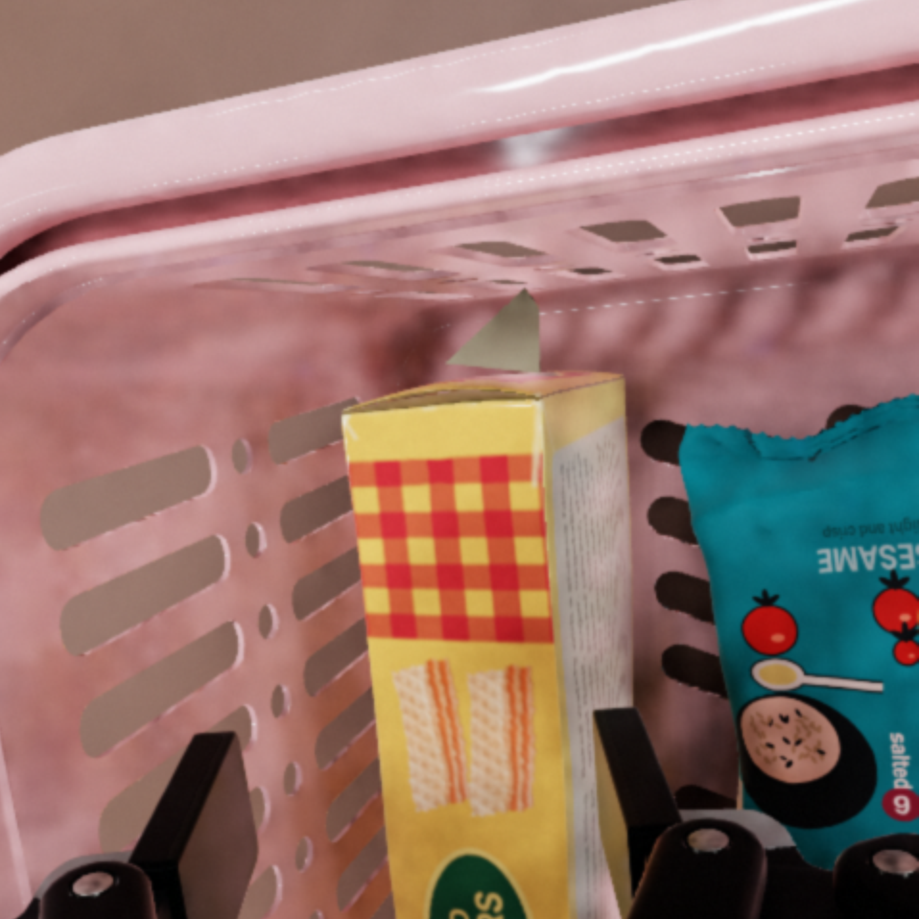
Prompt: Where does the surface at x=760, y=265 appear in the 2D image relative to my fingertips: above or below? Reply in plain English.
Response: The surface at x=760, y=265 appears above the fingertips in the 2D image.

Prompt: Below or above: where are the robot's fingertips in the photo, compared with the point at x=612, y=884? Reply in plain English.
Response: The robot's fingertips appear above the point at x=612, y=884 in the photo.

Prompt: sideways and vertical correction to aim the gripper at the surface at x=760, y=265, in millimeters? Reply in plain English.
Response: Correction is 71 millimetres to the right and 80 millimetres up.

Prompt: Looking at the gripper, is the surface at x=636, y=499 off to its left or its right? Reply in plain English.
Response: From what I can see, right.

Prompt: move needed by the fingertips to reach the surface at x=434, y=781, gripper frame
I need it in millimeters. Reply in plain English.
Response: Shift 2 millimetres to the right, 9 millimetres down and 16 millimetres forward.

